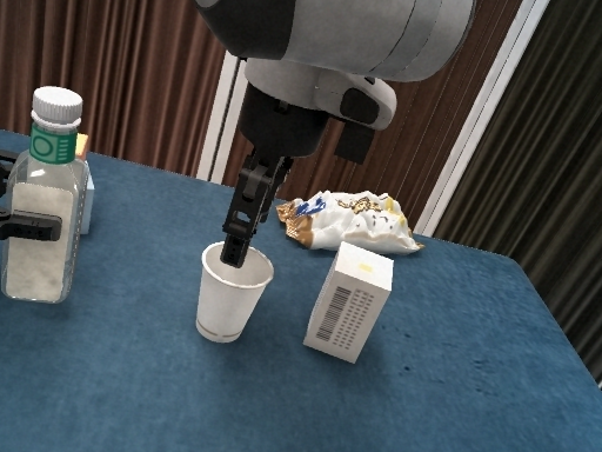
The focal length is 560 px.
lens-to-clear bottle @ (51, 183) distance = 46.1 cm
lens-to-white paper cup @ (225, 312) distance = 56.5 cm
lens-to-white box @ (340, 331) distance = 61.2 cm
